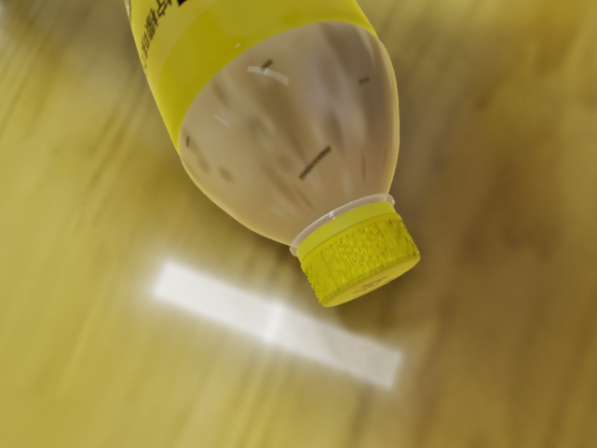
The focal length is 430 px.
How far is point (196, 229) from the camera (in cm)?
16.3
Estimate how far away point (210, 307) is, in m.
0.16
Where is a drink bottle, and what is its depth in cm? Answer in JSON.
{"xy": [300, 128], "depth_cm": 10.0}
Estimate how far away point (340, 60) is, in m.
0.10
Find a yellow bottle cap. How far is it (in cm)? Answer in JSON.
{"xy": [353, 264], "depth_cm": 10.5}
